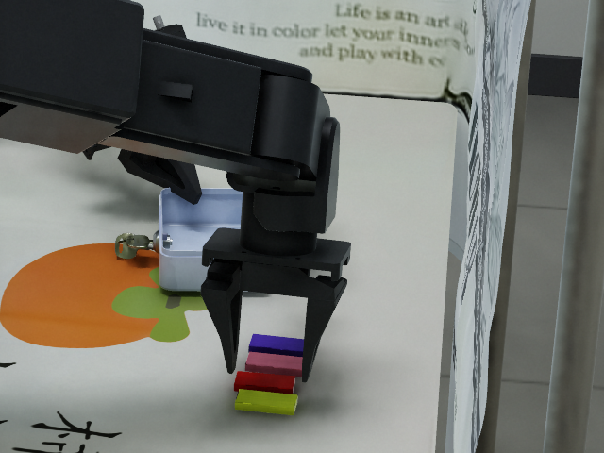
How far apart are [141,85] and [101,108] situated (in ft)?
0.20

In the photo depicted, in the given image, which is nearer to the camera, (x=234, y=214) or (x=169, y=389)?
(x=169, y=389)

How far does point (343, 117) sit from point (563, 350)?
1.07 m

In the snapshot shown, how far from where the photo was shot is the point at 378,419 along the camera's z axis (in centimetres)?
169.5

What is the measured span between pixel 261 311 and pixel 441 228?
8.98 inches

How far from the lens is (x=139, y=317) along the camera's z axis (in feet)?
5.98

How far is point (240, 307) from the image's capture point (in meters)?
1.72

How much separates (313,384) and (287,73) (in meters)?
0.27

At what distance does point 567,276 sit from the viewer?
3.748 ft

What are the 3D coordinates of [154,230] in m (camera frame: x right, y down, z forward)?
(-0.128, 0.004, 1.968)

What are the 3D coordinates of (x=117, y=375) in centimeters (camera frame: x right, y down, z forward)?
(-14.1, 11.3, 173.9)

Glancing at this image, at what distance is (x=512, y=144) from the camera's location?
2.32 m

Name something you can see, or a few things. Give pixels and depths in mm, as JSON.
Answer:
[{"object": "yellow domino", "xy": [258, 402], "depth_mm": 1696}]

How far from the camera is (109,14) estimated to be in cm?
148.5

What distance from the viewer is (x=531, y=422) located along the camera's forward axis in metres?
3.16

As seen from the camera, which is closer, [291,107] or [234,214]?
[291,107]

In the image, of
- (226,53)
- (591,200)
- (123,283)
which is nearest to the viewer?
(591,200)

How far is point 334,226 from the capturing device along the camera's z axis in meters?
1.99
